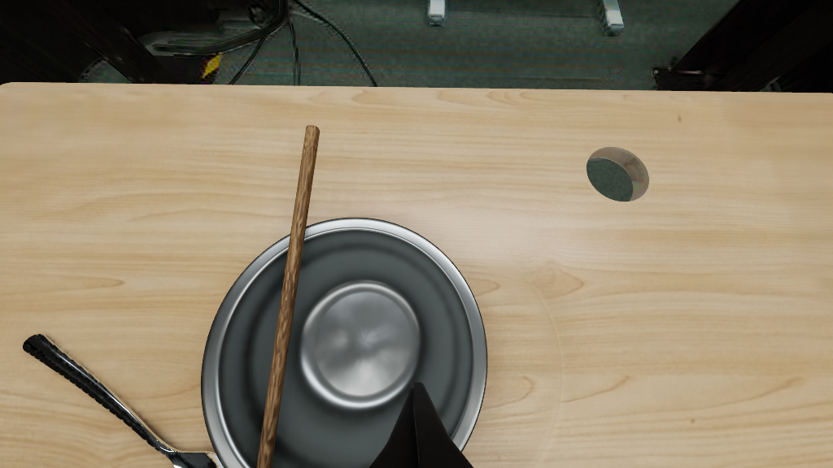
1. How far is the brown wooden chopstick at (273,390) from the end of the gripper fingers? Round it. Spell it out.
Seven centimetres
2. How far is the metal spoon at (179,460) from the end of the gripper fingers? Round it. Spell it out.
Seventeen centimetres
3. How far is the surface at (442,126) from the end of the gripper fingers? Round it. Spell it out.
Twenty-one centimetres
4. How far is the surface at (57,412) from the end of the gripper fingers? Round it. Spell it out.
Twenty-four centimetres
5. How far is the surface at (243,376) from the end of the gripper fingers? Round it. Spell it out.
Ten centimetres
